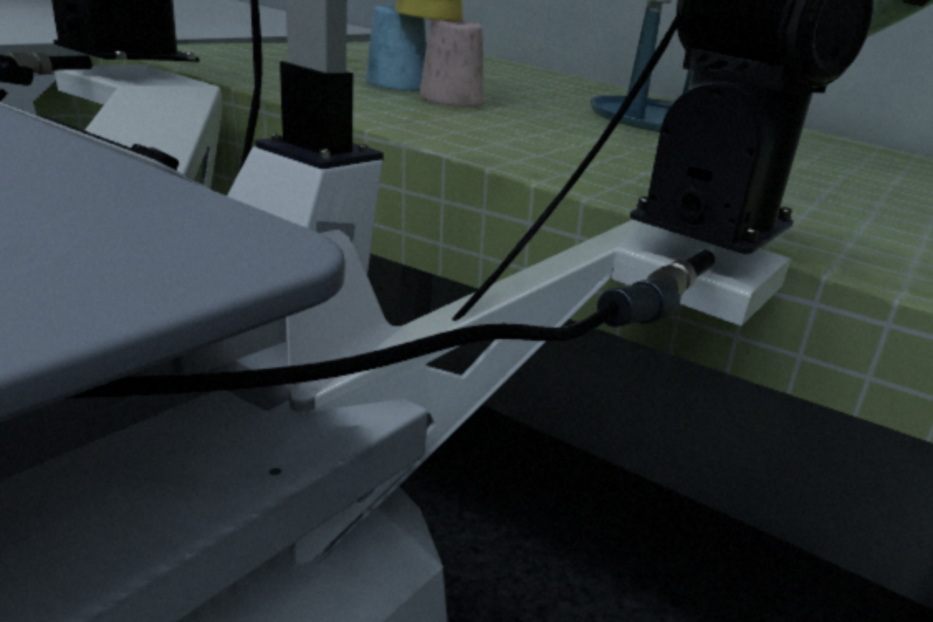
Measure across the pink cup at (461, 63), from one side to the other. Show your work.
Physical size: about 6.6 cm
Opposite edges: (423, 61), (482, 65)
Size in the image = sqrt((482 - 423)^2 + (65 - 61)^2) = 59 px
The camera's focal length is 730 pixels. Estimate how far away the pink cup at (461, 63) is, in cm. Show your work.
Distance from the camera = focal length * physical size / size in the image = 730 * 6.6 / 59 = 81.7 cm
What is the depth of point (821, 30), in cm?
37.8
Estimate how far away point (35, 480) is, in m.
0.336
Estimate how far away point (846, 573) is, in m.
1.249
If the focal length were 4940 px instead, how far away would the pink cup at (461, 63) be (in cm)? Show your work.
Distance from the camera = focal length * physical size / size in the image = 4940 * 6.6 / 59 = 552.6 cm
